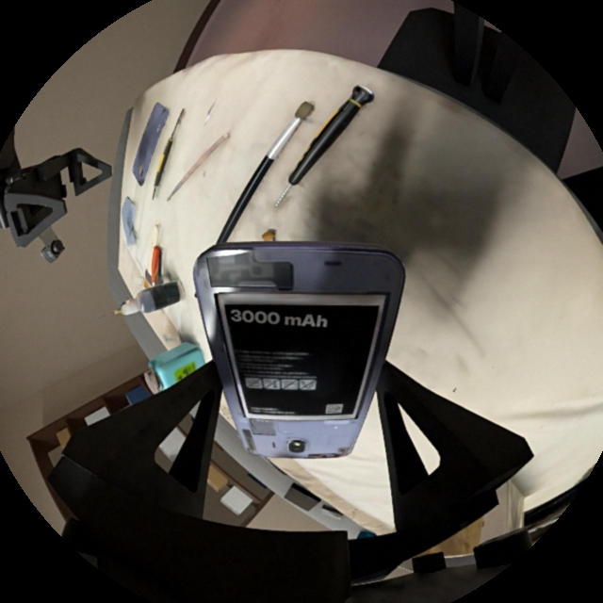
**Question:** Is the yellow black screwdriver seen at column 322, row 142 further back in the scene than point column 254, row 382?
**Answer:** Yes

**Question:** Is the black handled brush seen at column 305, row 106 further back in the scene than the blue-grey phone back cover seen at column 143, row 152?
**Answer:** No

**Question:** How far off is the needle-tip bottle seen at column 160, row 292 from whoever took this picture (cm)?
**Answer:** 28.7

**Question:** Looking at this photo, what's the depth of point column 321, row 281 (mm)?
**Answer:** 79

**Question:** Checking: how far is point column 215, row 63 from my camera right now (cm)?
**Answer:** 17.3

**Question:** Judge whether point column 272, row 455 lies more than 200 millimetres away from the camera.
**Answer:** No

